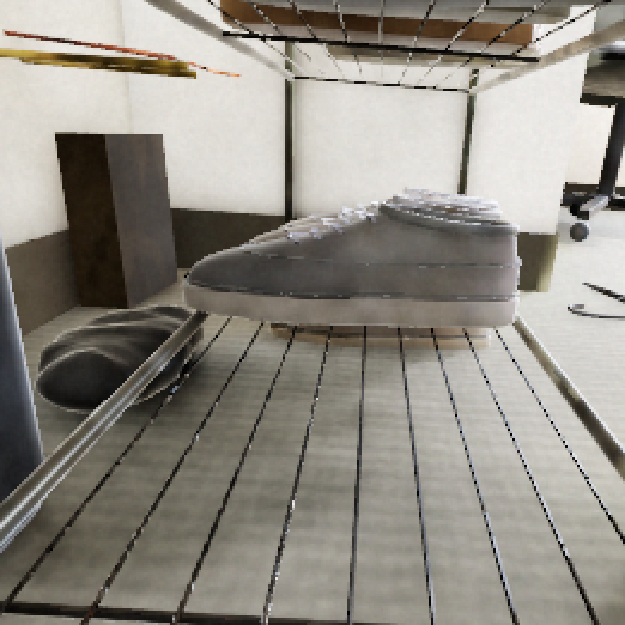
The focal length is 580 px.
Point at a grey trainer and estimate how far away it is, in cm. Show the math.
Location: (434, 281)
Endpoints: (199, 261), (517, 268)
Size in pixels = √((517 - 199)² + (268 - 261)²) = 318 px
Real size ≈ 25.4 cm
Distance = focal length · real size / size in pixels = 580 · 25.4 / 318 = 46.3 cm
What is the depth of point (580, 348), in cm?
77.1
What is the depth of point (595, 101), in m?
1.91
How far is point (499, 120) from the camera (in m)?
0.94
